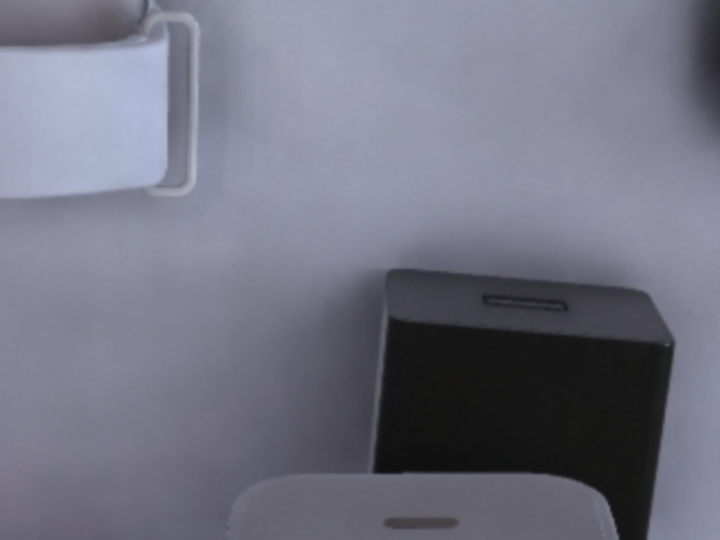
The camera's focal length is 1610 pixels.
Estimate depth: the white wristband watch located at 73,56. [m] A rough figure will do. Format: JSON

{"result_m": 0.20}

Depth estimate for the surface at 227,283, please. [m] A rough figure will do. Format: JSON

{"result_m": 0.25}

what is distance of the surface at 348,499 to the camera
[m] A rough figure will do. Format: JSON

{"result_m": 0.18}

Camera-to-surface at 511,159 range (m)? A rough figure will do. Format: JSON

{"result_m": 0.25}

